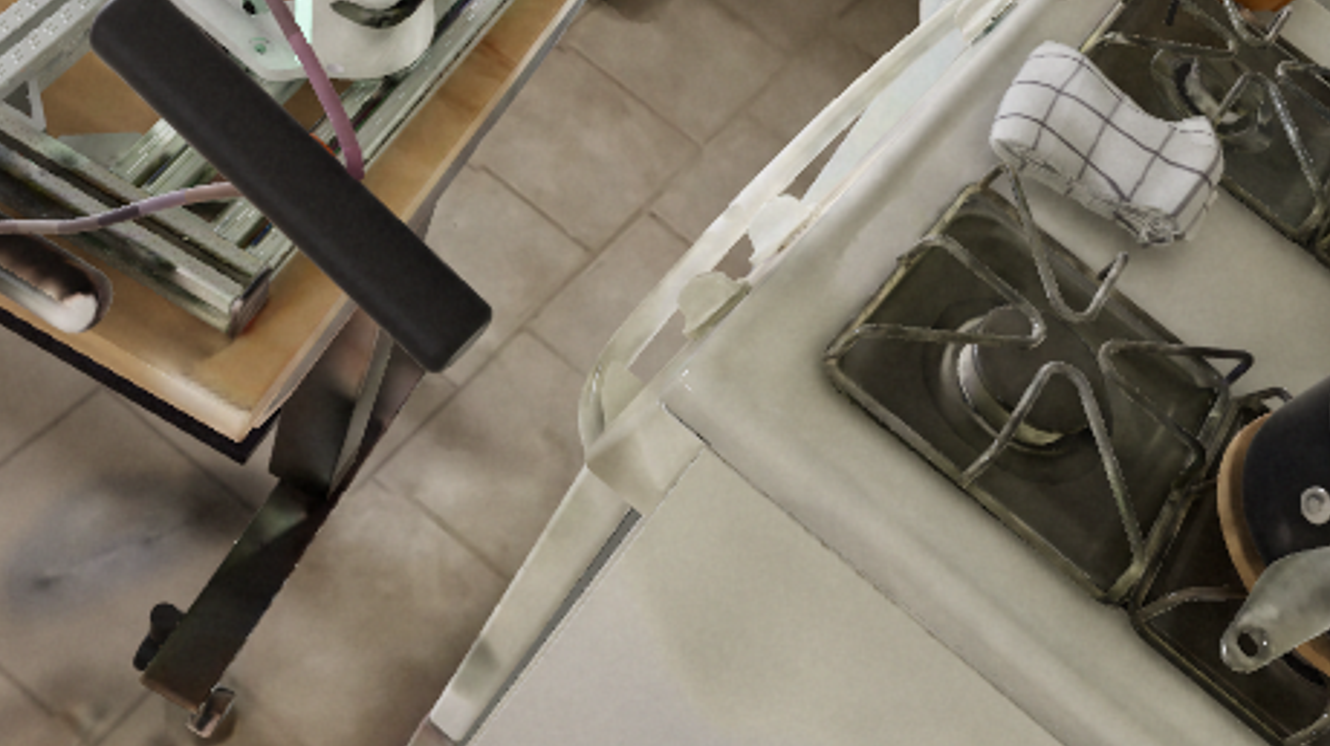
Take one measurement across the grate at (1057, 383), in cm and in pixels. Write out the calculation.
Real span: about 22.0 cm
Edge pixels: (899, 255), (1185, 487)
Apparent span = sqrt((1185 - 899)^2 + (487 - 255)^2) = 368 px
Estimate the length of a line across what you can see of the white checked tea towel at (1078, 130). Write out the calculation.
Real span: about 15.4 cm
Edge pixels: (1006, 91), (1211, 202)
Apparent span = sqrt((1211 - 1006)^2 + (202 - 91)^2) = 233 px
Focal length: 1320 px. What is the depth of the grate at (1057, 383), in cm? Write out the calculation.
Depth = focal length * real span / apparent span = 1320 * 22.0 / 368 = 78.9 cm
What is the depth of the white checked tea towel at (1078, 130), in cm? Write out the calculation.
Depth = focal length * real span / apparent span = 1320 * 15.4 / 233 = 87.2 cm
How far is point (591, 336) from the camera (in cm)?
184.5
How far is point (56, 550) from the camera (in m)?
1.454
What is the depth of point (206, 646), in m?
1.327
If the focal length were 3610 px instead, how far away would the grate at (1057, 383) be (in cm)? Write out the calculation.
Depth = focal length * real span / apparent span = 3610 * 22.0 / 368 = 215.8 cm
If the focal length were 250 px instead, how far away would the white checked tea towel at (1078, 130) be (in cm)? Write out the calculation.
Depth = focal length * real span / apparent span = 250 * 15.4 / 233 = 16.5 cm
